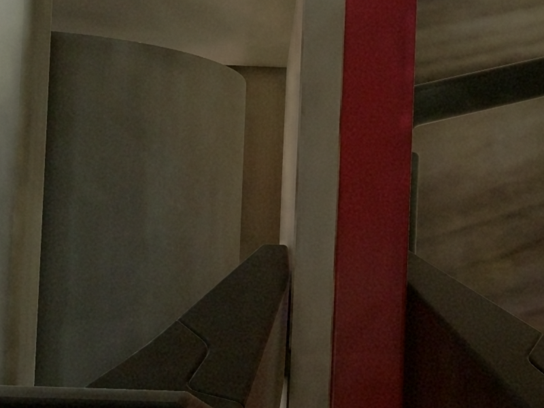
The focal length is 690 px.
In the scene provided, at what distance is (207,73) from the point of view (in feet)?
0.395

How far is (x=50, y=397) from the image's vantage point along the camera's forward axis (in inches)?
1.43

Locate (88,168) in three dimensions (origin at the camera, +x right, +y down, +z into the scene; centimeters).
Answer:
(-2.8, -0.6, 10.7)

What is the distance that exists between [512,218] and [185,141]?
0.356ft

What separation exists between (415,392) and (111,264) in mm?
50

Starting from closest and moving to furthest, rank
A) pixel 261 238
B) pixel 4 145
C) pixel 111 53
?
pixel 4 145
pixel 111 53
pixel 261 238

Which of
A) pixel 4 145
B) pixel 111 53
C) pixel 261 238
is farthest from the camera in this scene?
pixel 261 238

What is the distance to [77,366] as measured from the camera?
0.350 feet

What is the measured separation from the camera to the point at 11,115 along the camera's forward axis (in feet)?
0.254

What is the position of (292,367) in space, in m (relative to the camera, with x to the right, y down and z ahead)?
(0.003, 0.021, 0.088)

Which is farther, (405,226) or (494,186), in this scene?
(494,186)

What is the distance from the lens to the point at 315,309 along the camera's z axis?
0.291 feet

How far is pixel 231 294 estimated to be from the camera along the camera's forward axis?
85mm

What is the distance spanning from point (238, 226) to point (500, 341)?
0.228 ft

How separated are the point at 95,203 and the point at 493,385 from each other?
66 mm

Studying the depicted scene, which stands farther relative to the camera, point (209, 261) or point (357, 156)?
point (209, 261)

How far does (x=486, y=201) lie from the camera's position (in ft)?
0.618

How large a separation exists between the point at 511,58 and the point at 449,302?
124 millimetres

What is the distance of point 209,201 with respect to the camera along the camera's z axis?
0.122 meters

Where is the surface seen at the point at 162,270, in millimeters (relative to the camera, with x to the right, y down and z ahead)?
(-18, 11, 114)

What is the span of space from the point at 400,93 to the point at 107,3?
0.063 meters

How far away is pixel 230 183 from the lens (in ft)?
0.423

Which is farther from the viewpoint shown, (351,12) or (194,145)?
(194,145)
